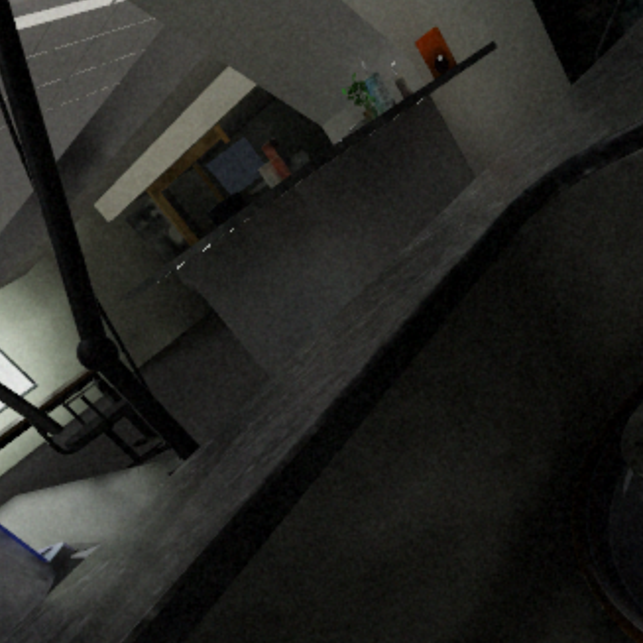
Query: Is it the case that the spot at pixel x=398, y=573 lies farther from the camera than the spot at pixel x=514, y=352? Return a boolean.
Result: false
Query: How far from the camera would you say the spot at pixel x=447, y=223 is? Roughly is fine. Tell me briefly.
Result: Roughly 37 cm.
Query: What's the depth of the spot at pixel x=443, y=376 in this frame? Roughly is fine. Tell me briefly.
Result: Roughly 26 cm.
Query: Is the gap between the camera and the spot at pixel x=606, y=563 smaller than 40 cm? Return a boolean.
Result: true
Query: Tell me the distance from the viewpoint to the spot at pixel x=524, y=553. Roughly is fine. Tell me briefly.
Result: Maybe 25 cm.
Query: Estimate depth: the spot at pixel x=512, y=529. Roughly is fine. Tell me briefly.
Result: Roughly 25 cm from the viewpoint.
